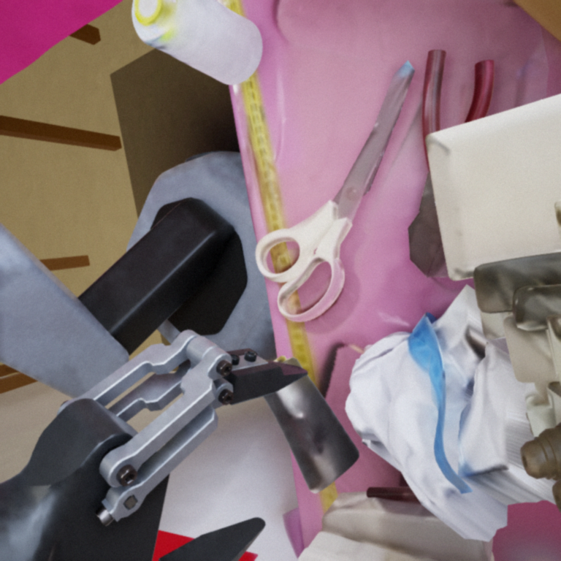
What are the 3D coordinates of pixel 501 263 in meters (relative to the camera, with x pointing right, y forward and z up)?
(0.115, 0.230, 0.009)

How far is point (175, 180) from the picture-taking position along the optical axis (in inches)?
42.02

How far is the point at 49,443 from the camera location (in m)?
0.14

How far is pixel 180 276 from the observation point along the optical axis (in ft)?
3.07

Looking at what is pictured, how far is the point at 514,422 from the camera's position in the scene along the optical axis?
0.765 ft

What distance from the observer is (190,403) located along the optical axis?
143 millimetres

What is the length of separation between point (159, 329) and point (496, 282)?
1.04 metres

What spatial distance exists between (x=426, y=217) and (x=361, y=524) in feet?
0.82

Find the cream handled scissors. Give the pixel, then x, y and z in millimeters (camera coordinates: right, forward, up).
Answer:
(327, 243), at (39, 366, 31)

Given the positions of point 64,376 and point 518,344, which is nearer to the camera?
point 518,344

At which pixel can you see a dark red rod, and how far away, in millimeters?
[402,491], 363 millimeters

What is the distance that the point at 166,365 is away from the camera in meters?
0.16

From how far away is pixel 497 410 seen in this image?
0.768 feet

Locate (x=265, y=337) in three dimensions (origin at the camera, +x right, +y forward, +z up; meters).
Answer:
(-0.035, 1.045, -0.134)

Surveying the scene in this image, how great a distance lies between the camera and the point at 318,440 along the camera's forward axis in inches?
14.35

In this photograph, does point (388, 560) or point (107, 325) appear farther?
point (107, 325)

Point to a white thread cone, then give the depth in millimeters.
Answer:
(218,42), 335 millimeters

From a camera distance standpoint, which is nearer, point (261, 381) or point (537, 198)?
point (261, 381)

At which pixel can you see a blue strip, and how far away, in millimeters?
(437, 391), 268 millimeters

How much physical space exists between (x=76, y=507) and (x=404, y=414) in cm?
19.8

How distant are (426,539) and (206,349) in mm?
272
